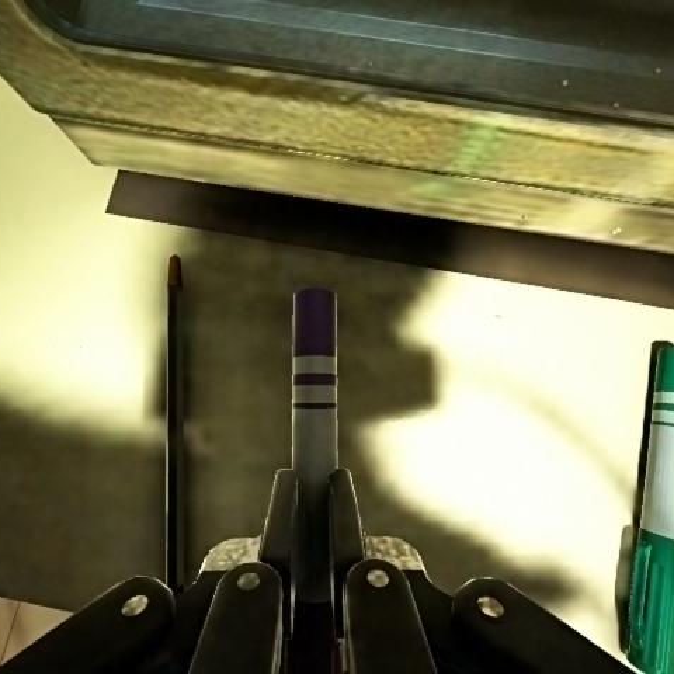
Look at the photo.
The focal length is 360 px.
The gripper-frame move from the fingertips to the dark pencil is 0.06 meters left, 0.03 meters down and 0.04 meters forward.
Distance from the fingertips to the green marker seen at (667, 514): 0.16 meters.
